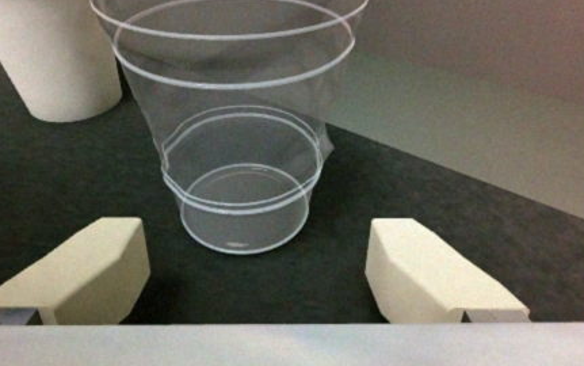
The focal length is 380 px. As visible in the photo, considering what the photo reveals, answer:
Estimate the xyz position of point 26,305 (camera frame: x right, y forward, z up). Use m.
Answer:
(-0.064, 0.086, -0.029)

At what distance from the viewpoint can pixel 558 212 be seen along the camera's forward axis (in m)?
0.201

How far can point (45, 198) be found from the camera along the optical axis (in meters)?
0.191

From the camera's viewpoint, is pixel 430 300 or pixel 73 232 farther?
pixel 73 232

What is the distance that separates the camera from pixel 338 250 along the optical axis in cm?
17.5

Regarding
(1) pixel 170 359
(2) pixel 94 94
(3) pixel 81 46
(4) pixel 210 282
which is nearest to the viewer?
(1) pixel 170 359

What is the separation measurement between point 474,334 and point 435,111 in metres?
1.911

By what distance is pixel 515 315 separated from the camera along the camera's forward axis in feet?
0.298

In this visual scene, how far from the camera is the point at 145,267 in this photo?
128mm

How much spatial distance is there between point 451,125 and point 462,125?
4.9 centimetres

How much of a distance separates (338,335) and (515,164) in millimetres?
1712

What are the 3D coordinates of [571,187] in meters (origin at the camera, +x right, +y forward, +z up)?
(1.026, 1.449, -0.019)

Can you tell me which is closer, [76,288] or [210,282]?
[76,288]

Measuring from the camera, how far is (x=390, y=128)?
5.622 feet

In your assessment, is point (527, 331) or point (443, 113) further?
point (443, 113)

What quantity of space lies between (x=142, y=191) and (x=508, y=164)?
163.8 cm

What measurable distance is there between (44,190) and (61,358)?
0.533 ft

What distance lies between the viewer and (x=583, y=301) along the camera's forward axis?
16.1cm

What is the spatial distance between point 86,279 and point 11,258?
0.098 m

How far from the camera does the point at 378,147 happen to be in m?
0.239

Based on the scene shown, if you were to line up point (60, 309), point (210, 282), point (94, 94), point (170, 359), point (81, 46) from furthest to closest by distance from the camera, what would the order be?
point (94, 94), point (81, 46), point (210, 282), point (60, 309), point (170, 359)

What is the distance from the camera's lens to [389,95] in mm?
1946

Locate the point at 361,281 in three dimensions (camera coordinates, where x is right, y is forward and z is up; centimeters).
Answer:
(2.9, 16.3, -4.2)
